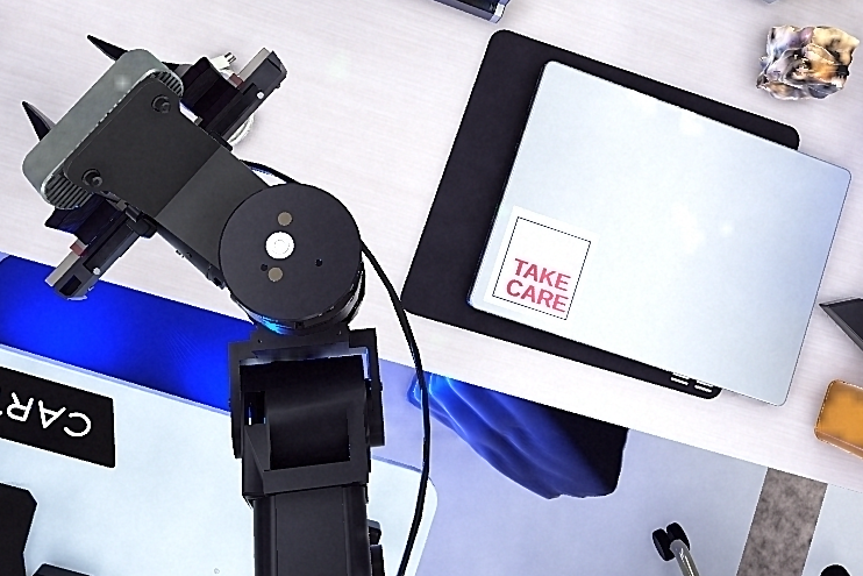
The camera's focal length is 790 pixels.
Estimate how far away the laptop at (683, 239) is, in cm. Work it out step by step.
Actual span ≈ 30.9 cm
Opposite edges: (504, 181), (819, 283)
Span in pixels = √((819 - 504)² + (283 - 181)²) = 331 px
Distance = focal length × actual span / span in pixels = 790 × 30.9 / 331 = 73.7 cm
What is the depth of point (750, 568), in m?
1.52
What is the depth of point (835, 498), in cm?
155.1
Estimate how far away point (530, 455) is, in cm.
105.0
